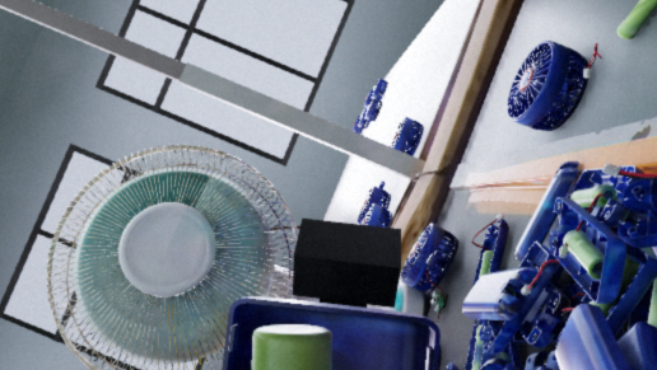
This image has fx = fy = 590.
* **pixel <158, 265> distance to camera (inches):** 29.9
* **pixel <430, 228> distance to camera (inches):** 30.3
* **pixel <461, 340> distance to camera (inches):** 25.6
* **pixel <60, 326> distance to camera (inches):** 31.2
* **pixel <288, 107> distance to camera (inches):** 39.4
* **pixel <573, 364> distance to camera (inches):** 12.8
